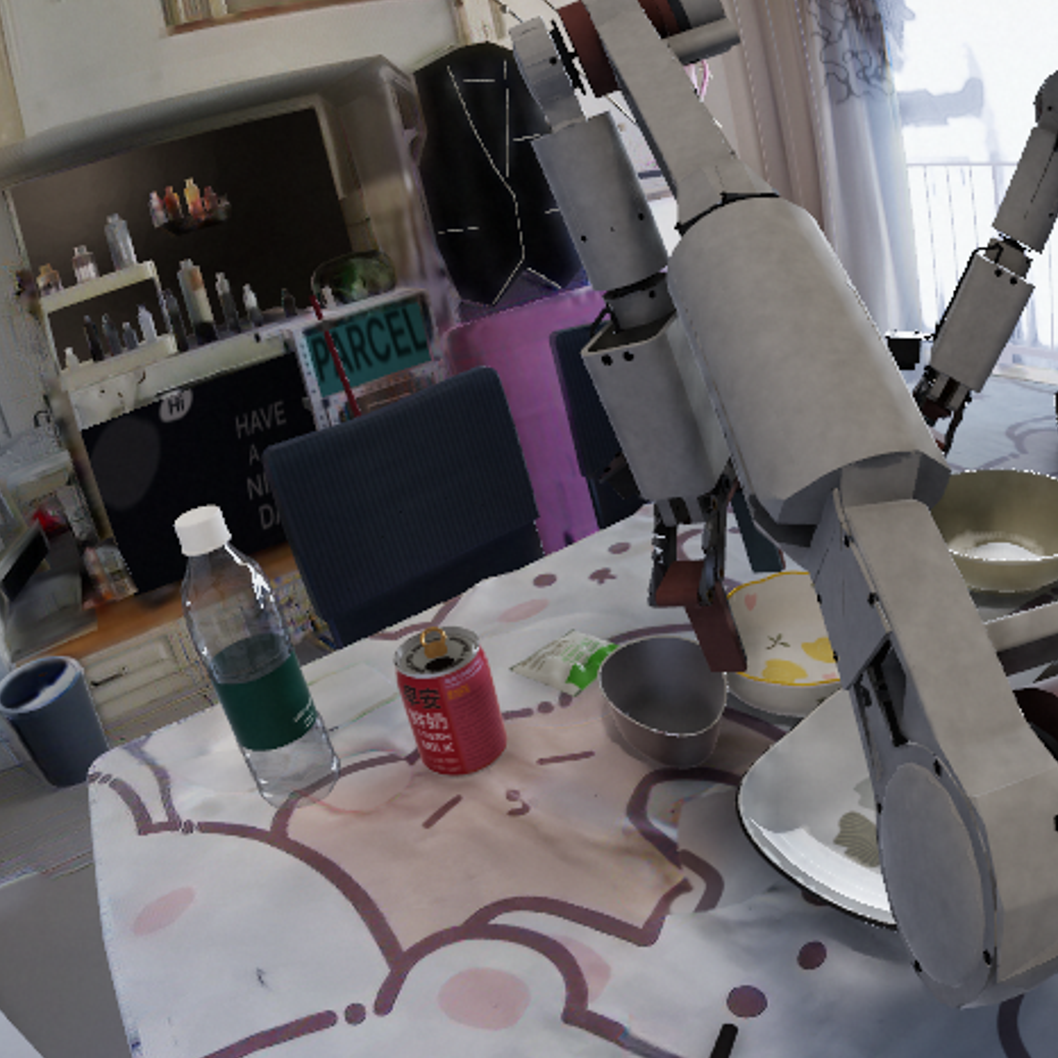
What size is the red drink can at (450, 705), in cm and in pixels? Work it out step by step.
Real size ≈ 10.8 cm
Edge pixels: (431, 626), (468, 776)
Size in pixels = √((468 - 431)² + (776 - 626)²) = 154 px
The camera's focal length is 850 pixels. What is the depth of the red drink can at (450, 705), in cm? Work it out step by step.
Depth = focal length · real size / size in pixels = 850 · 10.8 / 154 = 59.6 cm
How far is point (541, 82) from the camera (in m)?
0.34
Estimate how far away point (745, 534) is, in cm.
48.9
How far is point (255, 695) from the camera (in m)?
0.53
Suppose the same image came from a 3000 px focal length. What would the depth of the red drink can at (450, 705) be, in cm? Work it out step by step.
Depth = focal length · real size / size in pixels = 3000 · 10.8 / 154 = 210.4 cm
